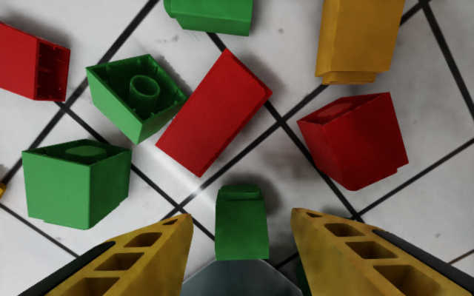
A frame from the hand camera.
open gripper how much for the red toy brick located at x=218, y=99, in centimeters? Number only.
3.2
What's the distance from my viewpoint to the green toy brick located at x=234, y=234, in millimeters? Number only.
89
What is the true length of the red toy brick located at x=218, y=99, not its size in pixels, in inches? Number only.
2.3
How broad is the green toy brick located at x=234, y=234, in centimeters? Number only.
3.2
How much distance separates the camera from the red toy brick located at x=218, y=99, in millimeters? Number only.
73
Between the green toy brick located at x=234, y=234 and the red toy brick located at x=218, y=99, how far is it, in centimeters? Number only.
7.7
